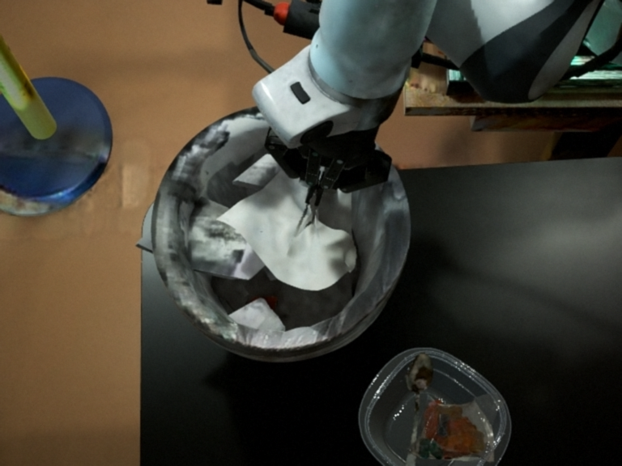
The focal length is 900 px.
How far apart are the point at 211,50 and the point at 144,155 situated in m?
0.314

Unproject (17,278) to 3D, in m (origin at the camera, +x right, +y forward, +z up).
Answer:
(-0.646, 1.974, -0.101)

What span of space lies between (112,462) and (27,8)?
1.130m

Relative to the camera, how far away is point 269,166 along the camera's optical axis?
3.325 ft

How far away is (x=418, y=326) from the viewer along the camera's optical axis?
1.207 meters

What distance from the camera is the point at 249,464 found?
3.767 feet

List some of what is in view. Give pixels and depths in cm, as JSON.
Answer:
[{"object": "flat packet", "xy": [448, 422], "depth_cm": 110.0}]

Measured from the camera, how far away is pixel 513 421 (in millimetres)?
1161

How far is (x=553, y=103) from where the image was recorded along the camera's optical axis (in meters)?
1.258

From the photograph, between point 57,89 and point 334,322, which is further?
point 57,89

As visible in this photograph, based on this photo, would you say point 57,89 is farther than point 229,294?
Yes

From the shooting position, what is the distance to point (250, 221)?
0.947m

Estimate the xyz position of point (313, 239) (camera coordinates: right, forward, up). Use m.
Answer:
(0.002, 0.926, -0.006)

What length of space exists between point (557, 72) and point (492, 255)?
1.809ft

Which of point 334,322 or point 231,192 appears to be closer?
point 334,322

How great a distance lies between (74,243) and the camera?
6.563 ft

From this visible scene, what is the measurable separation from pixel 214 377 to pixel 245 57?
1148 mm

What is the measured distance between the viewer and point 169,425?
1167 mm
